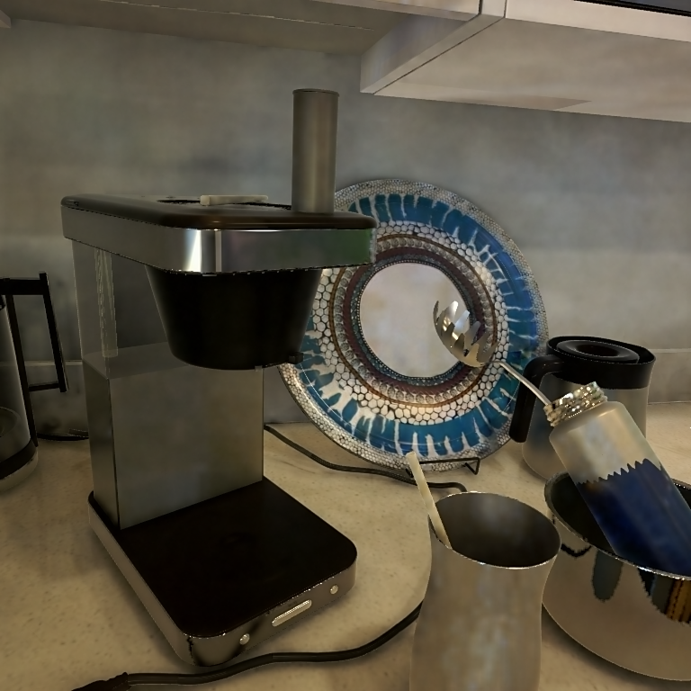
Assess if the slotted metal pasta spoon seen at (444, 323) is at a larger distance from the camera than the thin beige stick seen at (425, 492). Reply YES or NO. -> YES
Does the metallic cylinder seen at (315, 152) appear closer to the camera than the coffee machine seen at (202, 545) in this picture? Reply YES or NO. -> YES
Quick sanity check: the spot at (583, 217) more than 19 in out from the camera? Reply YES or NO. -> YES
